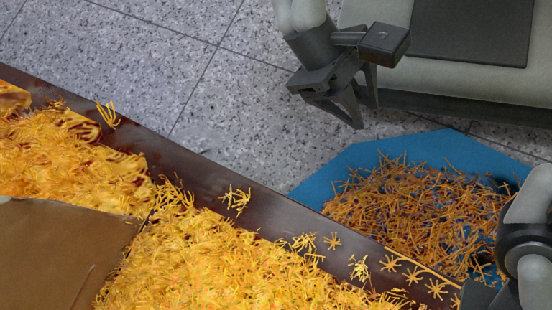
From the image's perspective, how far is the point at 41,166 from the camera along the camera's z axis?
795 millimetres

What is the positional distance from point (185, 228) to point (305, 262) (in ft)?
0.592

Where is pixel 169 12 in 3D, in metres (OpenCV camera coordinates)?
(-0.269, -0.360, 1.311)

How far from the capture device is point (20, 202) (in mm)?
502

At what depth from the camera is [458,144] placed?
1.033 m

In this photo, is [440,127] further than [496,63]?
Yes

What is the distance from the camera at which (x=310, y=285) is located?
2.123ft

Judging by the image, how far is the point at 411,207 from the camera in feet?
3.144

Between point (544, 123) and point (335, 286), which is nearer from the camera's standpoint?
point (335, 286)

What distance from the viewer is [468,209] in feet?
3.075

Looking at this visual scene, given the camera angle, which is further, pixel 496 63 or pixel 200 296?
pixel 496 63

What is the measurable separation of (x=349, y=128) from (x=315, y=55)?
55.0 cm

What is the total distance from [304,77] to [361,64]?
0.066 m

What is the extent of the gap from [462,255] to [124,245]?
1.995ft

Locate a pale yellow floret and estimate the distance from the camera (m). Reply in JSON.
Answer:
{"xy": [360, 266], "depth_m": 0.661}

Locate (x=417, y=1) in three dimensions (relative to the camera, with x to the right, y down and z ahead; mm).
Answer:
(253, -277, 934)

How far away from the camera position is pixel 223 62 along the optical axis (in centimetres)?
122.8

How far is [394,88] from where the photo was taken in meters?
0.958
